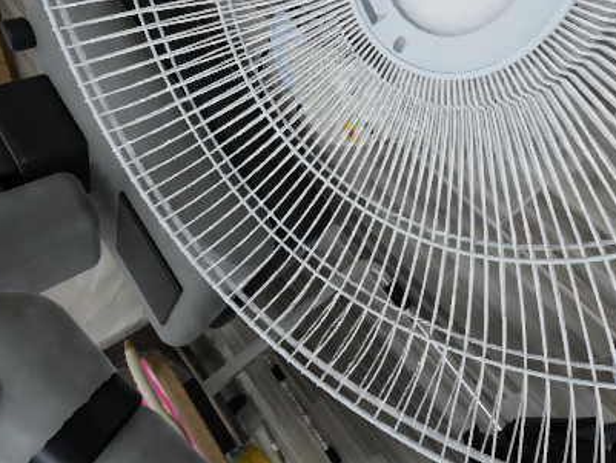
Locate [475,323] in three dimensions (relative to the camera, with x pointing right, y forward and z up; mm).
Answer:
(179, 494, -96)

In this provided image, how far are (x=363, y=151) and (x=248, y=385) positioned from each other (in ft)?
3.034

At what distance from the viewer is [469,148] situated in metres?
0.211

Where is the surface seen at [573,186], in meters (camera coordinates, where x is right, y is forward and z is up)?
(0.107, 0.183, 0.019)

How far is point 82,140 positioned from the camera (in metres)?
0.577

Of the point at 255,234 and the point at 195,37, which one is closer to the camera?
the point at 255,234

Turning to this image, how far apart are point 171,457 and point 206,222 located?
0.776 ft

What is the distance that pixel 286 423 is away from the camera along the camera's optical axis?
3.720 feet

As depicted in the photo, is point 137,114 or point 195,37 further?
point 195,37

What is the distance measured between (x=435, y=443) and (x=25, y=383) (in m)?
0.592

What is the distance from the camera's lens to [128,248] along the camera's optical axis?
63.9cm

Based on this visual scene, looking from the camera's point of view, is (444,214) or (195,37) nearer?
(444,214)

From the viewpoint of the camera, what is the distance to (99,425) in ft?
0.730

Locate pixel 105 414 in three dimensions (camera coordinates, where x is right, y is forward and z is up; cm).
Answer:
(-10.1, 22.6, -8.9)

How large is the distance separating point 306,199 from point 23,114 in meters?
0.395

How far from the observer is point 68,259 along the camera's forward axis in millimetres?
575

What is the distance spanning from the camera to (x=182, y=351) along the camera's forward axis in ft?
4.080

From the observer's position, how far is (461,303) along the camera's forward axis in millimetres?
495

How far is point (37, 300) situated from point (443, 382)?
490mm

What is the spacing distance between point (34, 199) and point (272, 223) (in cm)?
29.3

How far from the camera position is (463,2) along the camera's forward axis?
0.174 m
